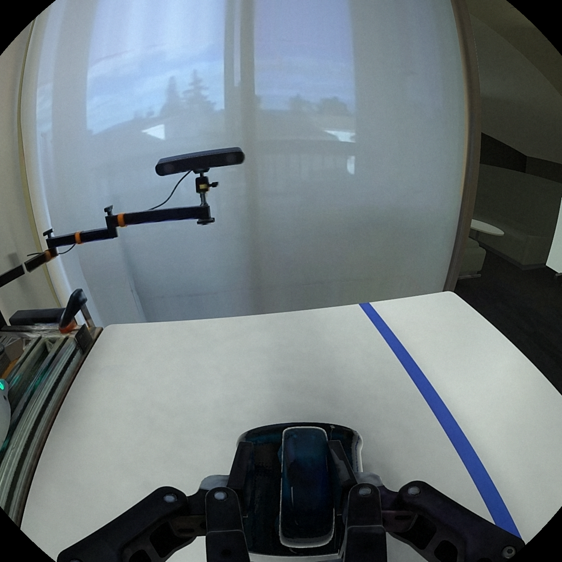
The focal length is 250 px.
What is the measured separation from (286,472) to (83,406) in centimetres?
31.5

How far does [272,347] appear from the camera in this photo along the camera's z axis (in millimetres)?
362

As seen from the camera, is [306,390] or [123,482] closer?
[123,482]

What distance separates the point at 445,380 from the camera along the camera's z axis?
0.909ft

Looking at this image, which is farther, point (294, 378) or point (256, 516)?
point (294, 378)

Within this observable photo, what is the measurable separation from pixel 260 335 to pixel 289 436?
0.901 feet

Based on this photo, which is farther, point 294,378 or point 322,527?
point 294,378

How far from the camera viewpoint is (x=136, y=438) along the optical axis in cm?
21.0

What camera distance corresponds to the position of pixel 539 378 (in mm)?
228

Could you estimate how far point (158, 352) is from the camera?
13.51 inches

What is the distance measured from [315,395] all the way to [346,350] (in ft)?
0.322

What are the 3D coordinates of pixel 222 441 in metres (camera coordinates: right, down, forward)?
(-0.062, 0.173, 0.223)

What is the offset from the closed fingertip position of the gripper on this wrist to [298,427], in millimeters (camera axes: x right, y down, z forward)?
(5, -11, 12)

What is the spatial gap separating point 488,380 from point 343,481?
34.5cm

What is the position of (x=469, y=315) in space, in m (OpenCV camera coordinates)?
(0.390, 0.070, 0.407)

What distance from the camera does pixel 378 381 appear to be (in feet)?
0.962

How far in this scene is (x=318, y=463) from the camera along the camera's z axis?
96 millimetres

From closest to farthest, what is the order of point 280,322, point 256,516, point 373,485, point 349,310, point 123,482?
point 373,485, point 256,516, point 123,482, point 280,322, point 349,310

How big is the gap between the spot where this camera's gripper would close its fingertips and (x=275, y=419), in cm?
15.4

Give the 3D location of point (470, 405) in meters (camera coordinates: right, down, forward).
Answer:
(0.249, 0.164, 0.231)

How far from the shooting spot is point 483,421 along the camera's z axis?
0.204 meters

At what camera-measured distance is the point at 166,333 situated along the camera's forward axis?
0.386 m

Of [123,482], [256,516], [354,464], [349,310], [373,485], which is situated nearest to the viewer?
[373,485]

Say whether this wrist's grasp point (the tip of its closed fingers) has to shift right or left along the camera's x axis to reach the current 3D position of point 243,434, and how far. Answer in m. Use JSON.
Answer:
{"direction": "left", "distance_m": 0.032}

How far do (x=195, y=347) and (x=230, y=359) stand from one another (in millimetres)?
64

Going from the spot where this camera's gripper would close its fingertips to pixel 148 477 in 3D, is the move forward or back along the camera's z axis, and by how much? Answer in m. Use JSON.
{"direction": "forward", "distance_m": 0.060}

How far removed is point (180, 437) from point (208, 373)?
0.103m
